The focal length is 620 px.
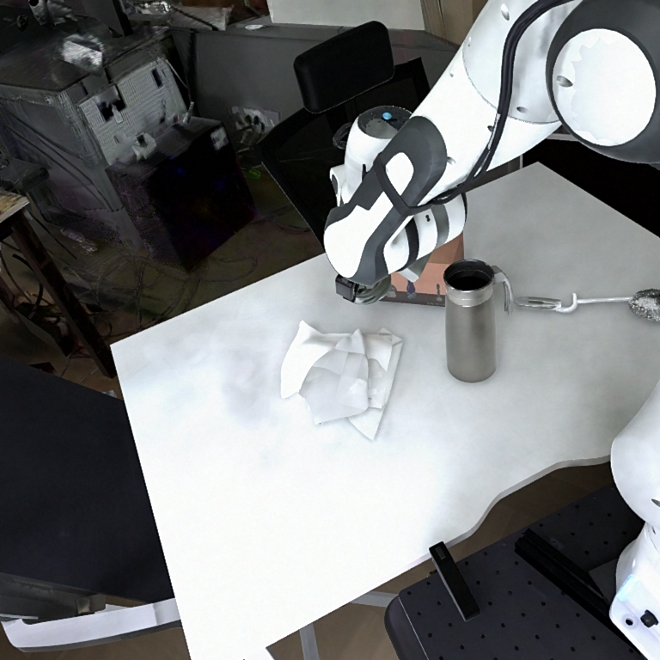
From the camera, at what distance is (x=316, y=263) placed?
153.5 cm

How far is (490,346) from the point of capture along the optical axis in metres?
1.13

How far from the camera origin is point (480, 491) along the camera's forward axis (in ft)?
3.37

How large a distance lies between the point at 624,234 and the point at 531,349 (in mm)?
413

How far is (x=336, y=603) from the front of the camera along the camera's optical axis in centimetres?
94.6

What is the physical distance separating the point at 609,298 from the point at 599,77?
0.99m

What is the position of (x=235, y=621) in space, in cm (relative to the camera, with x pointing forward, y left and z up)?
(94.9, 14.3, -44.3)

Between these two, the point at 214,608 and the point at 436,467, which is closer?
the point at 214,608

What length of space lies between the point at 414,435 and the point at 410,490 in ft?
0.37

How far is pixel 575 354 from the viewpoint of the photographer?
119.0cm

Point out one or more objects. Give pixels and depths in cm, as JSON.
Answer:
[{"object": "white crumpled paper tissue", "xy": [295, 375], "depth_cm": 123.4}, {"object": "silver metal jug", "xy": [477, 293], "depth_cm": 103.7}, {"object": "grey brush", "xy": [641, 307], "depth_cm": 119.2}]

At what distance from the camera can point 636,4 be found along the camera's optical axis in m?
0.33

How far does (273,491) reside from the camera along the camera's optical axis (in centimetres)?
109.8

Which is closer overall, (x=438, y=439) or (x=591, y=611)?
(x=591, y=611)

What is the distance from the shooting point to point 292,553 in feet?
3.31

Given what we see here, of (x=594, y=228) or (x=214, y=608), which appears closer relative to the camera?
(x=214, y=608)

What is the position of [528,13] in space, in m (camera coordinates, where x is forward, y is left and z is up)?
(0.382, -0.122, 0.193)

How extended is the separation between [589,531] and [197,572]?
0.60m
